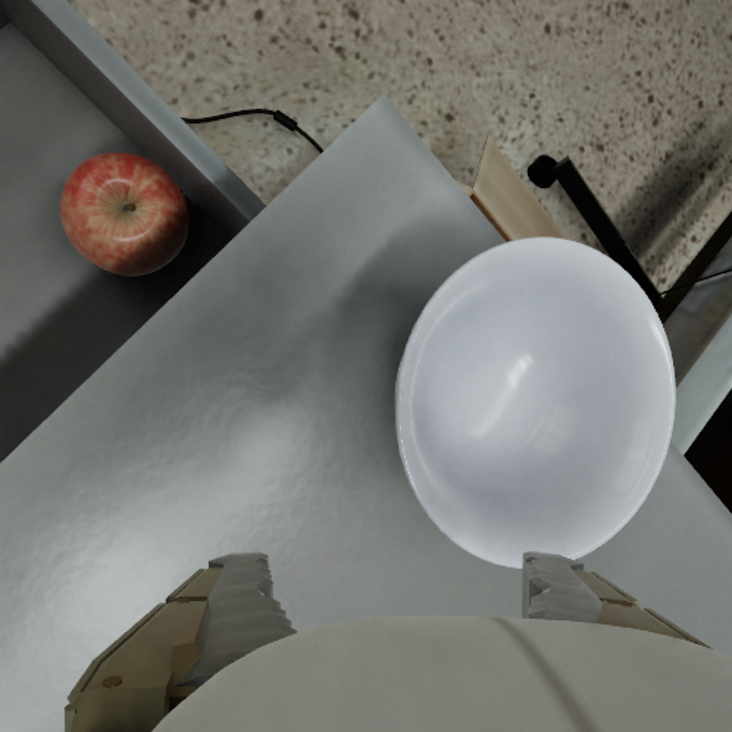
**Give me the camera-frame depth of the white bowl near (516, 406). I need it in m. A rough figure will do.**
Looks like 0.27 meters.

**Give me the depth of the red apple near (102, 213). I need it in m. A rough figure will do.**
Looks like 0.36 meters.

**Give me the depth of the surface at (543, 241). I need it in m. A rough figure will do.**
Looks like 0.21 meters.

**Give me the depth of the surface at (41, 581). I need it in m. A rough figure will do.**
Looks like 0.22 meters.

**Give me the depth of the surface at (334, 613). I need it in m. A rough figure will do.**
Looks like 0.26 meters.

